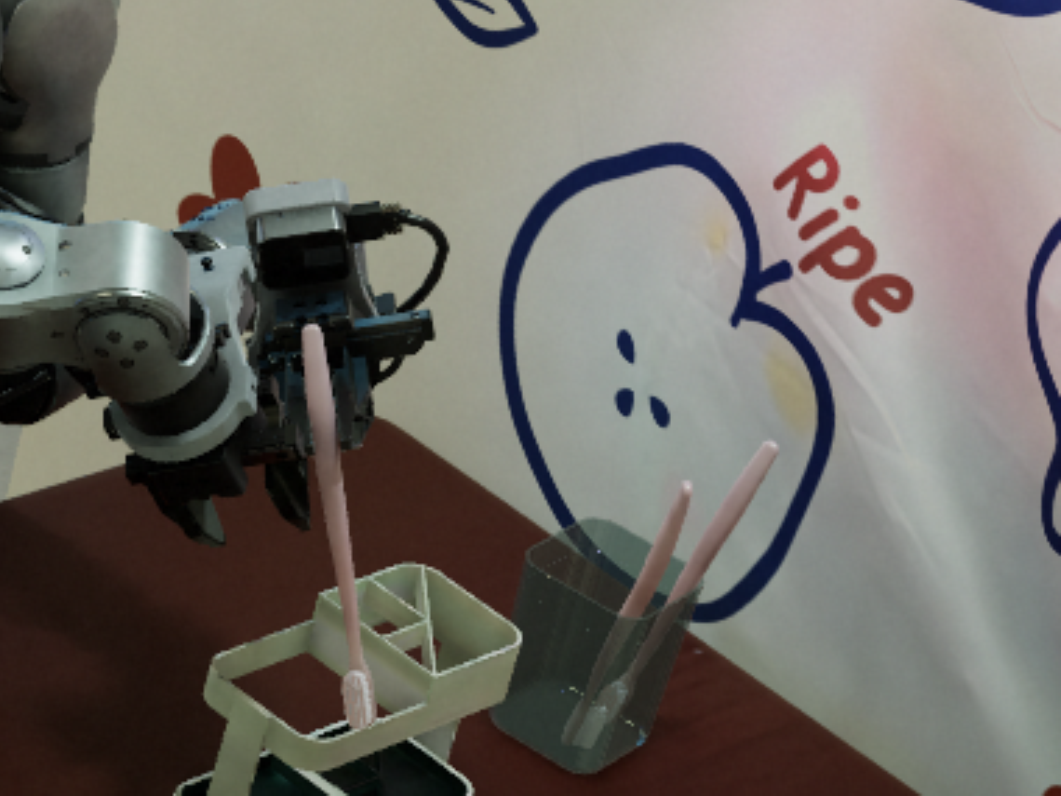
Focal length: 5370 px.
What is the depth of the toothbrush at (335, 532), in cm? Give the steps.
Real span ≈ 18.6 cm
Edges: (307, 324), (363, 728)
Span in the image = √((363 - 307)² + (728 - 324)²) = 408 px
Distance from the camera = focal length × real span / span in the image = 5370 × 18.6 / 408 = 244.8 cm
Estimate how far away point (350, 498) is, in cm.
290.5
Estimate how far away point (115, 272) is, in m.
2.240
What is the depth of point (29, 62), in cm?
260.3
